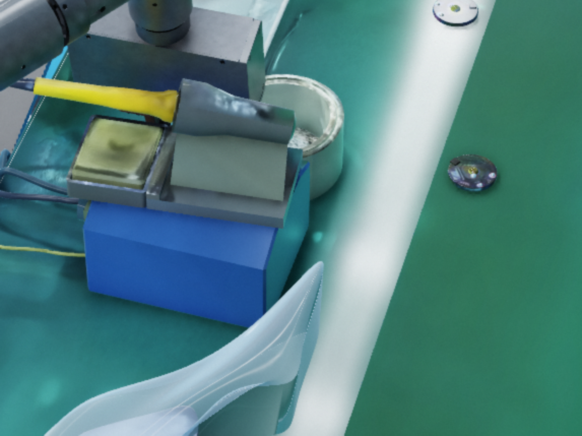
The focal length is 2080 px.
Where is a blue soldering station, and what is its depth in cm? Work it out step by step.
Pixel: (184, 271)
Opposite edges: (87, 276), (303, 239)
Size in pixels = √((303 - 87)² + (276 - 239)²) = 219 px
Actual size ≈ 17.1 cm
Depth = focal length · actual size / size in pixels = 2080 · 17.1 / 219 = 162.4 cm
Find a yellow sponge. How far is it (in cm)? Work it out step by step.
Pixel: (103, 164)
Opposite edges: (81, 148), (154, 159)
Size in pixels = √((154 - 81)² + (159 - 148)²) = 74 px
Actual size ≈ 5.6 cm
Depth = focal length · actual size / size in pixels = 2080 · 5.6 / 74 = 157.4 cm
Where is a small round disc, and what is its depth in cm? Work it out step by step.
Pixel: (467, 171)
Opposite edges: (448, 173), (496, 173)
Size in pixels = 496 - 448 = 48 px
Actual size ≈ 4.0 cm
Depth = focal length · actual size / size in pixels = 2080 · 4.0 / 48 = 173.3 cm
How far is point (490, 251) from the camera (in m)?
1.644
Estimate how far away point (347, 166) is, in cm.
170.8
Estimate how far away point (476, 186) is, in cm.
168.9
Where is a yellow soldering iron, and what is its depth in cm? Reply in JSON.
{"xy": [104, 96], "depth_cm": 151.7}
